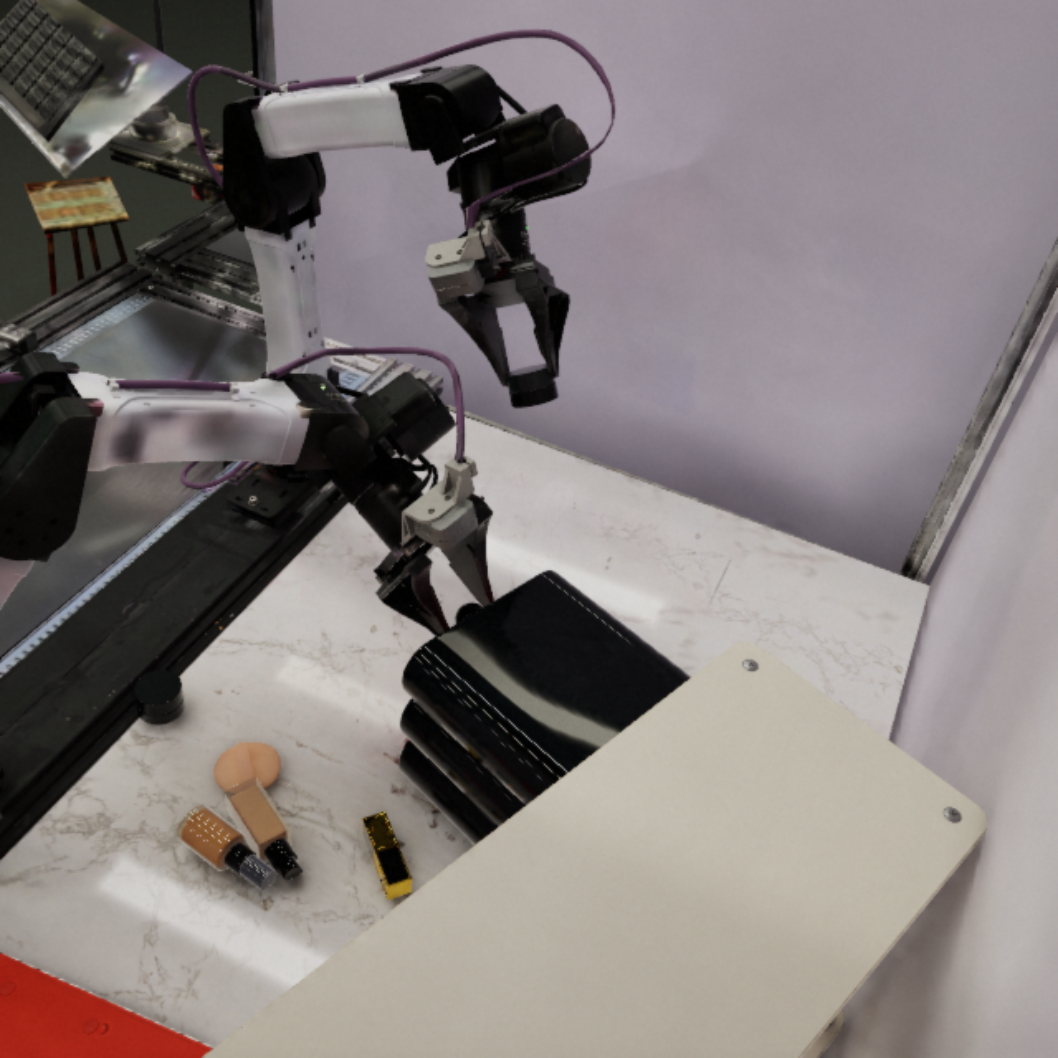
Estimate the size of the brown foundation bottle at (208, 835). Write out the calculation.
Real size ≈ 6.9 cm
Edge pixels: (183, 816), (243, 861)
Size in the image = sqrt((243 - 183)^2 + (861 - 816)^2) = 75 px
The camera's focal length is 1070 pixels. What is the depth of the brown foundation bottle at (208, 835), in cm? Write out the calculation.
Depth = focal length * real size / size in the image = 1070 * 6.9 / 75 = 98.4 cm
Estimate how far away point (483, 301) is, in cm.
100.4
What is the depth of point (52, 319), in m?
1.595
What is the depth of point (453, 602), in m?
1.237
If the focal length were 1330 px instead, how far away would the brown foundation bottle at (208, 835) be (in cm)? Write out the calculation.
Depth = focal length * real size / size in the image = 1330 * 6.9 / 75 = 122.4 cm
